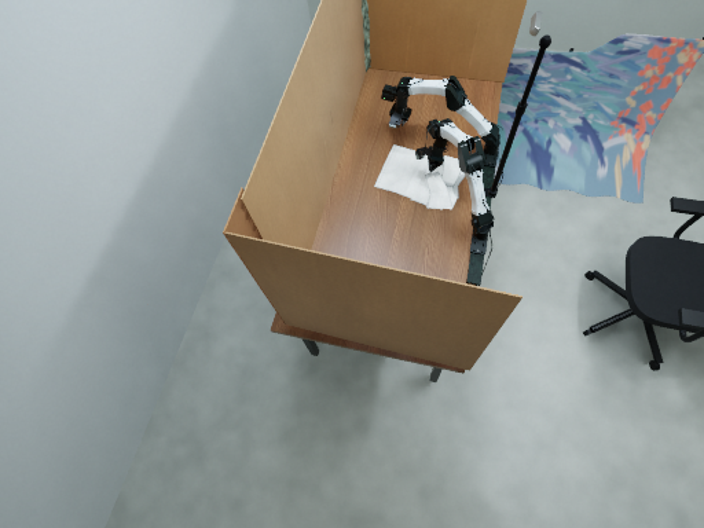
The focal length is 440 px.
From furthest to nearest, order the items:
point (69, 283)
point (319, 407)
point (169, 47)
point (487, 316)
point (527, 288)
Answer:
1. point (527, 288)
2. point (319, 407)
3. point (169, 47)
4. point (69, 283)
5. point (487, 316)

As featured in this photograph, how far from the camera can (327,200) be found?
7.258ft

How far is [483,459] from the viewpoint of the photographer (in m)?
2.31

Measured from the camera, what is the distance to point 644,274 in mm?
2185

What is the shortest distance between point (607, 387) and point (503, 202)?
1.28m

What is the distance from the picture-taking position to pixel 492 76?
2447mm

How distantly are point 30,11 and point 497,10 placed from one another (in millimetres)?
1909

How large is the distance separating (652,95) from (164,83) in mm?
2873

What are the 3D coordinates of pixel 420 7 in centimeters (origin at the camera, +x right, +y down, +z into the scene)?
(33.8, -127.5, 219.6)

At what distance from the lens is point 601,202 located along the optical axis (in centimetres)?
292.7

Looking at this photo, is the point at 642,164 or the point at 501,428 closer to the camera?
the point at 501,428

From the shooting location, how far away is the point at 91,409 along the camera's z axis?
2046mm

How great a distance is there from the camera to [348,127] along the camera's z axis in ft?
7.88

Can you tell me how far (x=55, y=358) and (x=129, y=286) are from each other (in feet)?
1.55

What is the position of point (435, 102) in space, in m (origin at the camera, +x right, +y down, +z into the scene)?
(0.460, -0.893, 2.443)

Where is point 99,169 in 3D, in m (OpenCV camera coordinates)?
(-1.048, -0.391, 1.835)

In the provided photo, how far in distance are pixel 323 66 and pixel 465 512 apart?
2.20 metres

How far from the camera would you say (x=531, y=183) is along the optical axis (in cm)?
302.9

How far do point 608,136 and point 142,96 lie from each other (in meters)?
2.88

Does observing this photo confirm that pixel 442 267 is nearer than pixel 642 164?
Yes

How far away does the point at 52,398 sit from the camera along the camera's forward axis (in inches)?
71.28

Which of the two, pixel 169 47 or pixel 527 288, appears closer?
pixel 169 47

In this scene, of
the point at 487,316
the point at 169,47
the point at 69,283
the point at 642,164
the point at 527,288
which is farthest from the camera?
the point at 642,164
